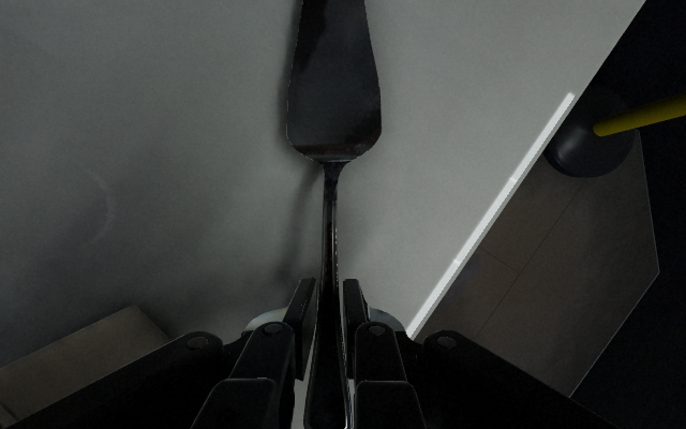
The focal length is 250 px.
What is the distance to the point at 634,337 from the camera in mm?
1040

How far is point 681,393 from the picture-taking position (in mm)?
1053

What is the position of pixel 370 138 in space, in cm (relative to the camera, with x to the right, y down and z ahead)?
(1.3, -3.7, 12.1)

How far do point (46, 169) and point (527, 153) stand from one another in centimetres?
26.7

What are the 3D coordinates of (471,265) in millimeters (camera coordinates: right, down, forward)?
(520, 207, 1017)

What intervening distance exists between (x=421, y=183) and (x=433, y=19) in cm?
8.9

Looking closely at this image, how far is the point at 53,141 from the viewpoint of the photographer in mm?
137

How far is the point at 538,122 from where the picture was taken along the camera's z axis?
140mm

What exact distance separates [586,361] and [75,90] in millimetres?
1618

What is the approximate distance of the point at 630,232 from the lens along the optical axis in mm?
1017

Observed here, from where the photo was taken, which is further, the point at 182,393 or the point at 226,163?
the point at 226,163

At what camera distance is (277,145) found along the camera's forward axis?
0.139 m

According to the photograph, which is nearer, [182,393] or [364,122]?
[182,393]

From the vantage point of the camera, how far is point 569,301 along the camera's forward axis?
40.46 inches

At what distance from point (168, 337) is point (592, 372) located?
5.142ft

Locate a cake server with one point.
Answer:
[329, 63]

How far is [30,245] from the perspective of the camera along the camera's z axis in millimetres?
140

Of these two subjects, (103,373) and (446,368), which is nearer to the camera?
(446,368)
